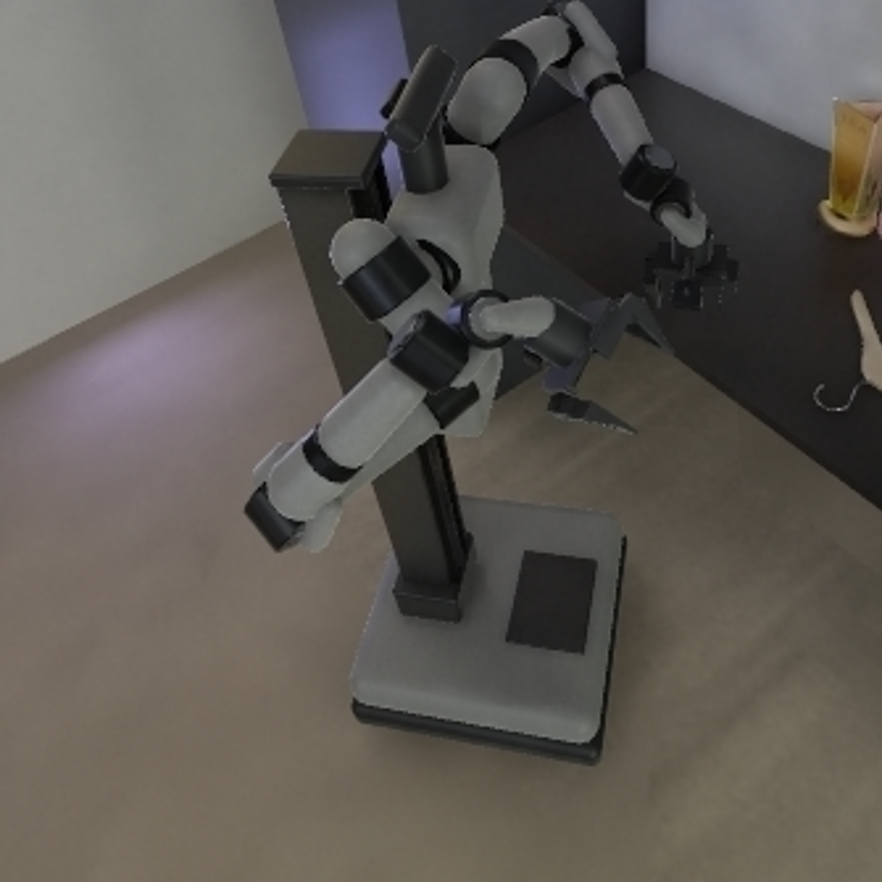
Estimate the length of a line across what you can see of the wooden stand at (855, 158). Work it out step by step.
Actual span ≈ 23.6 cm
Opposite edges: (841, 236), (866, 100)
Span in pixels = √((866 − 841)² + (236 − 100)²) = 138 px
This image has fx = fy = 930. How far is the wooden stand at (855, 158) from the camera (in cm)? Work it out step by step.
Distance = focal length × actual span / span in pixels = 930 × 23.6 / 138 = 159.0 cm
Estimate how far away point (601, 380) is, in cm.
247.7
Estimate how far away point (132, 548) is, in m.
2.284
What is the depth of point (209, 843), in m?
1.758
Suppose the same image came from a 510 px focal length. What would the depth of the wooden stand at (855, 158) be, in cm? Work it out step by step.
Distance = focal length × actual span / span in pixels = 510 × 23.6 / 138 = 87.2 cm
